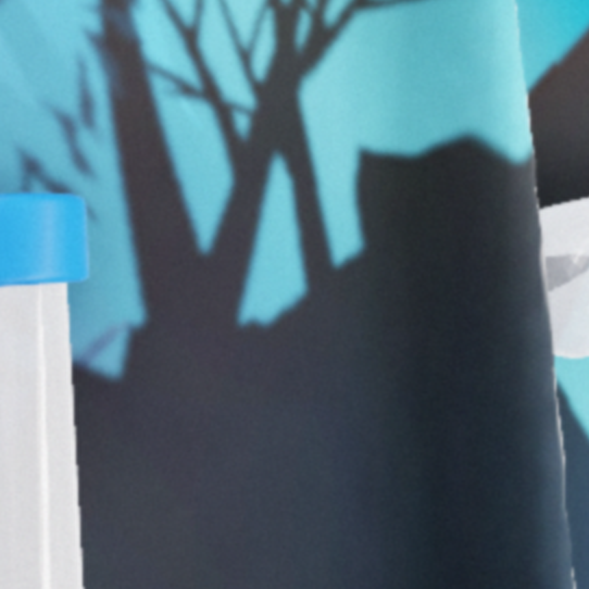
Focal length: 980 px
The estimated depth of the surface at 77,298 from the camera is 14.0 cm.
Of the surface at 16,122 and the surface at 507,42, the camera is farther from the surface at 507,42.
The surface at 355,159 lies at roughly 17.1 cm from the camera.
The z-distance from the camera to the surface at 450,520 is 17.0 cm.
A string stretched from the surface at 16,122 to the surface at 450,520 would measure 9.6 cm.
From the viewpoint of this photo, the surface at 316,81 is 16.7 cm away.
The camera sees the surface at 479,324 at a depth of 16.9 cm.
